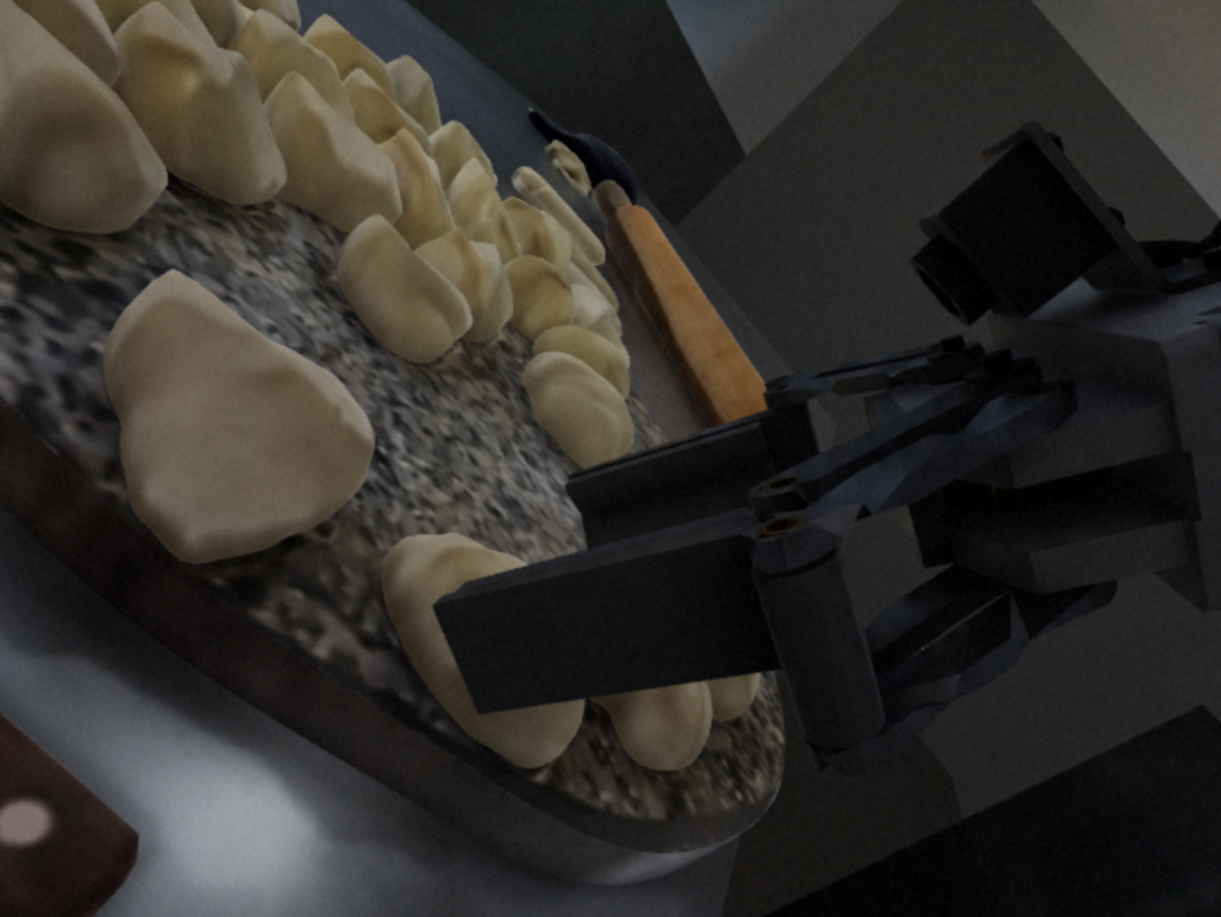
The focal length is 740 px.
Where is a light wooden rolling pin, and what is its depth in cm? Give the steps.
Position in the image: (692, 331)
Endpoints: (647, 316), (700, 286)
Span in the image = sqrt((700 - 647)^2 + (316 - 286)^2) = 61 px
Real span: about 6.2 cm
Depth = focal length * real span / span in the image = 740 * 6.2 / 61 = 75.2 cm
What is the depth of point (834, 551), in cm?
8.8
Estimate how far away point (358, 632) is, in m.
0.16
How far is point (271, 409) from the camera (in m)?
0.15
